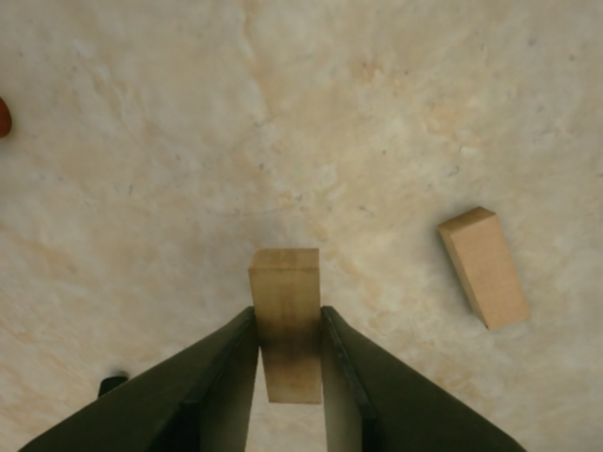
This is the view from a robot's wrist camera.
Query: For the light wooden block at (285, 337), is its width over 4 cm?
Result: No
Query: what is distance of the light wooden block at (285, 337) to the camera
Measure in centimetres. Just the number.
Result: 9.8
